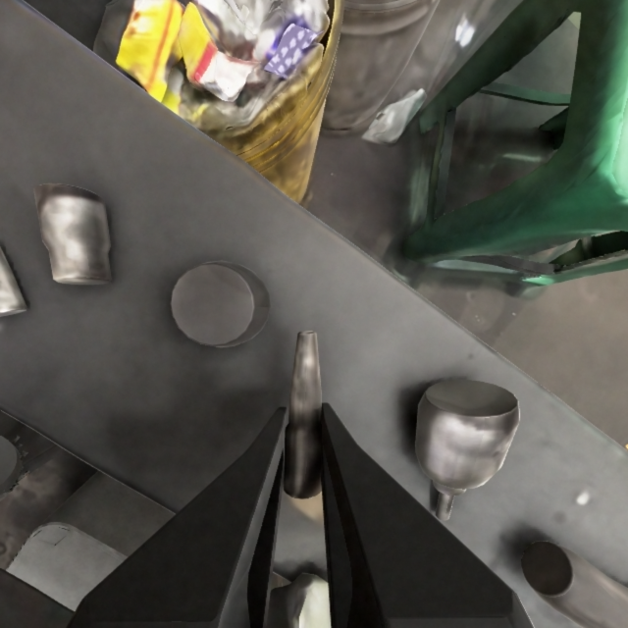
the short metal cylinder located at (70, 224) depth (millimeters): 112
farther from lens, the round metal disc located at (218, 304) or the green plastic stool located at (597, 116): green plastic stool
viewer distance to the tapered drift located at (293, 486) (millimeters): 100
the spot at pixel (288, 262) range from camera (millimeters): 137
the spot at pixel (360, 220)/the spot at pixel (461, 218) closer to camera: spot at pixel (461, 218)
